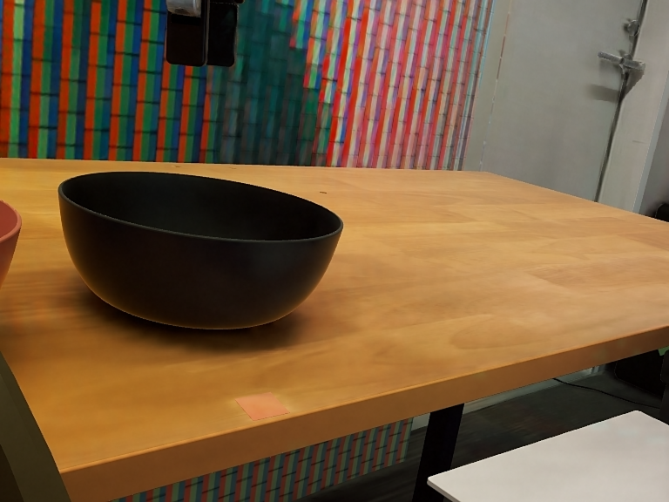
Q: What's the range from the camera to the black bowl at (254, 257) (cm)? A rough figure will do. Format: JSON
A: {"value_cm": 43}
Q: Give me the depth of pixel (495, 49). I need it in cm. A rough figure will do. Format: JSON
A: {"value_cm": 208}
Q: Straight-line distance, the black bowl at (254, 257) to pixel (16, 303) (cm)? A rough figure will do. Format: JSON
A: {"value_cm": 15}
